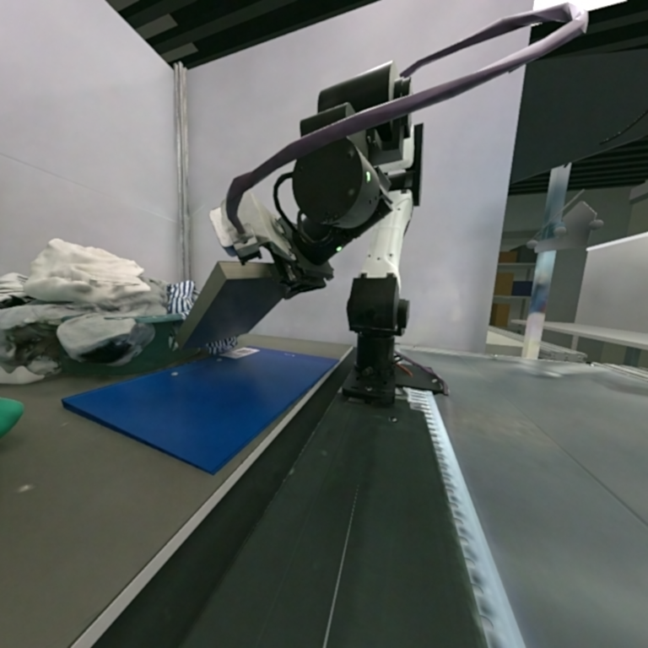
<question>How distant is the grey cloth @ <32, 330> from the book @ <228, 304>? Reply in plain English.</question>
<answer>~0.259 m</answer>
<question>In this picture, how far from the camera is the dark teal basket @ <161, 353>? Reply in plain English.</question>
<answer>0.375 m or so.</answer>
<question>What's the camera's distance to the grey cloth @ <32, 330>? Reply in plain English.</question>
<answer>The depth is 0.288 m.</answer>
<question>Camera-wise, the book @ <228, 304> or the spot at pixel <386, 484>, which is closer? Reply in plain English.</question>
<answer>That's the spot at pixel <386, 484>.</answer>
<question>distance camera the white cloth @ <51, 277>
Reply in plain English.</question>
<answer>It's 0.326 m away.</answer>
